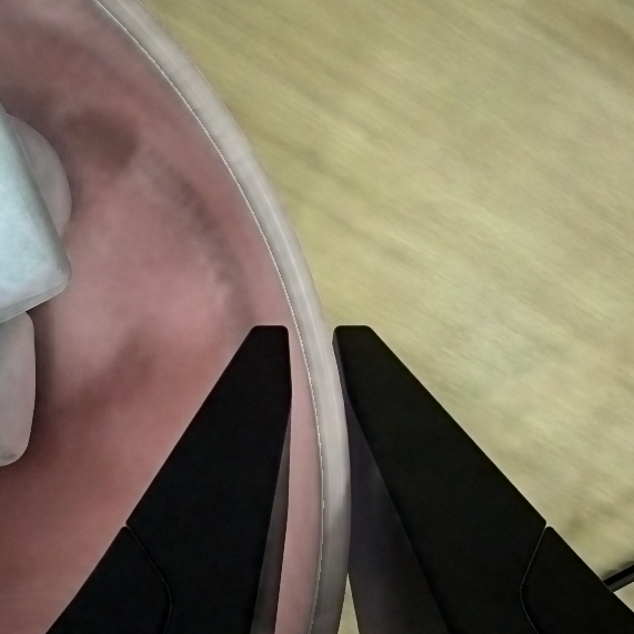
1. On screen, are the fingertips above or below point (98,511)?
Above
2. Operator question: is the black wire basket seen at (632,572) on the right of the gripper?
Yes
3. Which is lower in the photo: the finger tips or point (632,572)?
Point (632,572)
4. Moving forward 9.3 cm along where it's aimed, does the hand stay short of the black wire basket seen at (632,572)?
No
